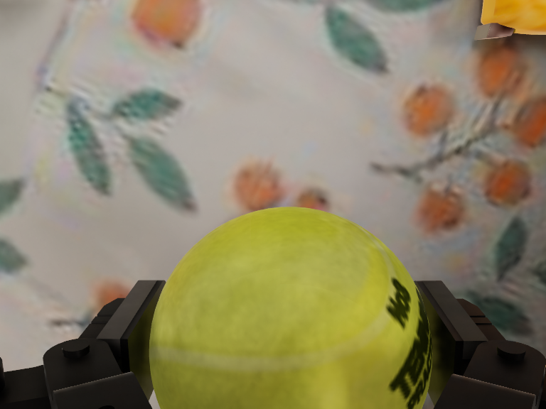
**Question:** Which is the closer of the two, the spot at pixel (517, 401) or the spot at pixel (344, 317)?
**Answer:** The spot at pixel (517, 401) is the nearer one.

**Question:** Please report the distance between the lens and the spot at pixel (218, 393).
**Answer:** Roughly 0.106 metres from the viewpoint.

**Question:** Compute the depth of the spot at pixel (436, 356) in camera coordinates.
**Answer:** Close to 0.126 metres.

**Question:** How far away from the viewer does the spot at pixel (197, 358) sit?
**Answer:** 0.109 metres.

**Question:** How far away does the spot at pixel (296, 272) sit from the point where this was shot?
**Answer:** Around 0.110 metres.

